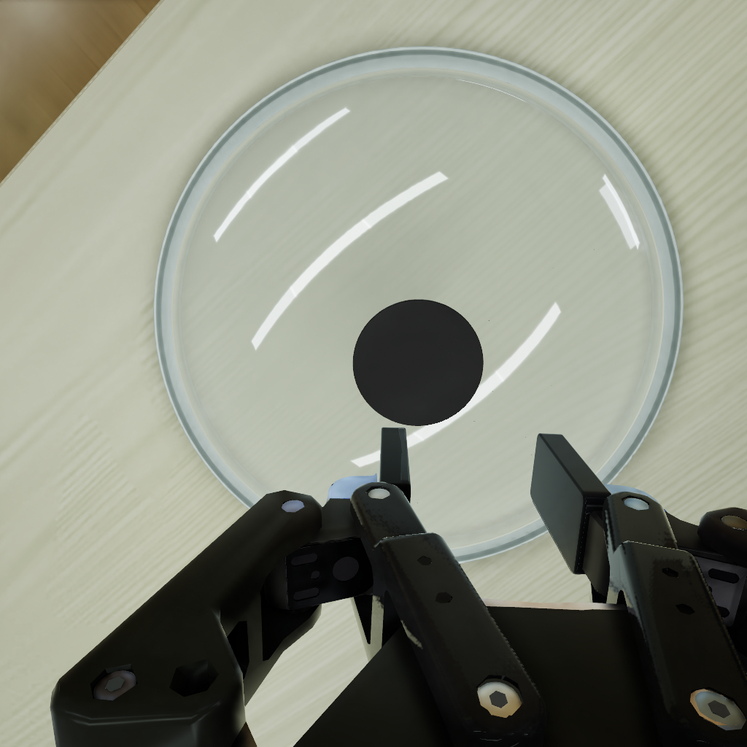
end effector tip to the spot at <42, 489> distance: 30 cm
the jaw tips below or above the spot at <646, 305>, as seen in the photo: below
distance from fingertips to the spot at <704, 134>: 23 cm
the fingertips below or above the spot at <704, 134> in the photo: below
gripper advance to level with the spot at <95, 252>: 16 cm
